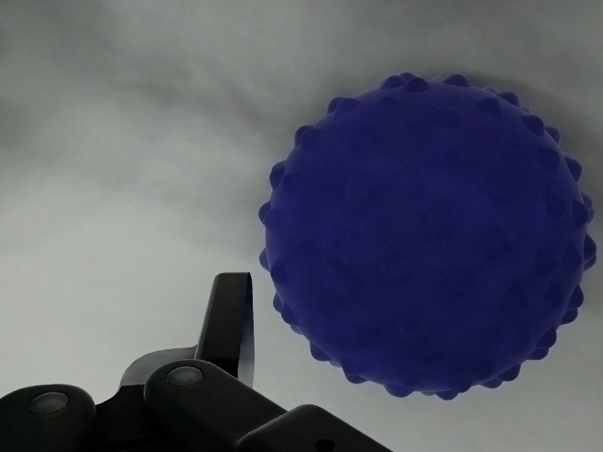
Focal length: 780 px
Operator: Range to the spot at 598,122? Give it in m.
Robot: 0.239
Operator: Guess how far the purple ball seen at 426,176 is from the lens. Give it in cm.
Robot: 16.9
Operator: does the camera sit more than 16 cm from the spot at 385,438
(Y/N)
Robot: Y.
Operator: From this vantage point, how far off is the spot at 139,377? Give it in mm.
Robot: 123
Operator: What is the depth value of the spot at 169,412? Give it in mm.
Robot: 106
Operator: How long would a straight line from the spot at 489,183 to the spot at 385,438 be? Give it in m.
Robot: 0.138
